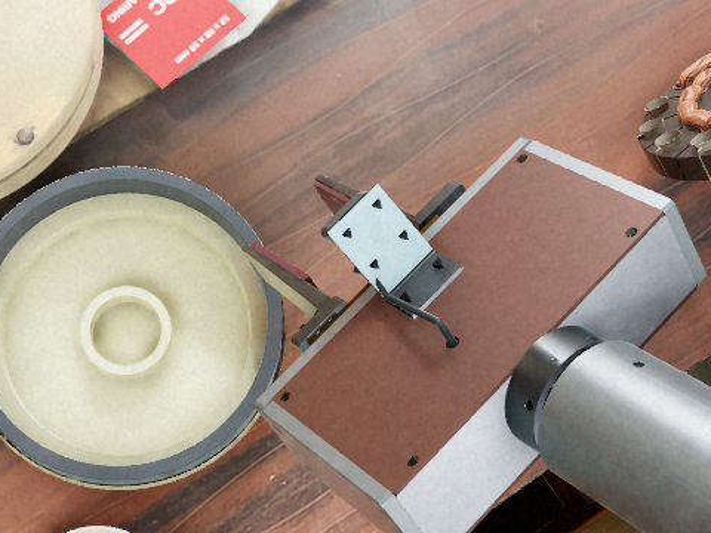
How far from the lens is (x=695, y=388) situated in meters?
0.480

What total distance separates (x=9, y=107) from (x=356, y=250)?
235mm

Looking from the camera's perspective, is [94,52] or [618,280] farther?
[94,52]

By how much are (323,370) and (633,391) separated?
0.126 m

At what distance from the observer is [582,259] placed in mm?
537

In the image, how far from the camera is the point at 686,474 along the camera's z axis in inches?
17.94

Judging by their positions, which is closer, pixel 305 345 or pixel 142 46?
pixel 305 345

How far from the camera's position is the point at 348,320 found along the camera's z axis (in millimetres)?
570

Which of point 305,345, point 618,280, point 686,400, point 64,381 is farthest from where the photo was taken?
point 64,381

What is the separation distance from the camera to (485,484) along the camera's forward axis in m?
0.531

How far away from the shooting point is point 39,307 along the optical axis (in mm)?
741

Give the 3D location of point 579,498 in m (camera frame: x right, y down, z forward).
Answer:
(0.219, 0.226, 1.468)

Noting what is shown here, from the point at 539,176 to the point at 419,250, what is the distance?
55 mm

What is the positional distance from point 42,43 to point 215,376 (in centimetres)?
18.2

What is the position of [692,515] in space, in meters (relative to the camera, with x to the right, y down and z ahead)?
(0.101, 0.075, 0.452)

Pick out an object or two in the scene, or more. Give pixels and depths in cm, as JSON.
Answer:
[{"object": "open fan housing", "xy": [129, 375], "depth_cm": 72.6}]

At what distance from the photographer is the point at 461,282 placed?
0.557 metres

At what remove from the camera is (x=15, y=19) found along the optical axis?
2.362ft
